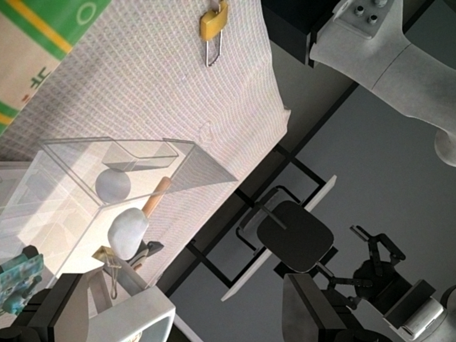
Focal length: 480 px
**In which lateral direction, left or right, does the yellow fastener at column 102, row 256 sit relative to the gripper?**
Left, as far as I can tell.

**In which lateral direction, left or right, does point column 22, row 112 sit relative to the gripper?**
Left, as far as I can tell.

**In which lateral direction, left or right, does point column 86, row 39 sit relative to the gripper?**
Left, as far as I can tell.

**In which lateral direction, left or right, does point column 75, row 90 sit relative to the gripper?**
Left, as far as I can tell.

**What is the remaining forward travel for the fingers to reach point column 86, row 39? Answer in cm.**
About 30.6 cm.

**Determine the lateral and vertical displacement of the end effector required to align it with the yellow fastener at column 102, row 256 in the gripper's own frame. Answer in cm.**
Shift 7.0 cm left and 7.9 cm down.

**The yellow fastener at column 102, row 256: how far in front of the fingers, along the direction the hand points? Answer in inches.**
10.1 in or so.

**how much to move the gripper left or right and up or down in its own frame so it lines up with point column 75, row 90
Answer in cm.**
Move 10.6 cm left and 6.2 cm up.

